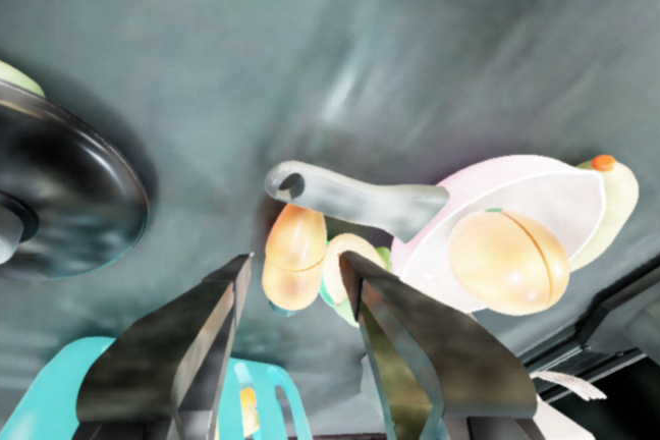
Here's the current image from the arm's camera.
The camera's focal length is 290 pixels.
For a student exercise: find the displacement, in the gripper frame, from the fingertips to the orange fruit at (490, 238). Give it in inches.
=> right by 3.9, then up by 0.1, then forward by 0.5
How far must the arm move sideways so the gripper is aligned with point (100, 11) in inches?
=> left by 2.6
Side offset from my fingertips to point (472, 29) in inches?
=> right by 2.9
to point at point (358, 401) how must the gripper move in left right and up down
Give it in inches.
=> right by 3.3, then down by 12.5
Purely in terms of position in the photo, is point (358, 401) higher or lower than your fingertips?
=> lower
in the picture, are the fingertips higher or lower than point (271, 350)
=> higher
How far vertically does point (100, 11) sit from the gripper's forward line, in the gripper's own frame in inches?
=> up by 4.0
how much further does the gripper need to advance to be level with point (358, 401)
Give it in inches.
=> 3.7
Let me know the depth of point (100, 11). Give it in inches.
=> 3.9
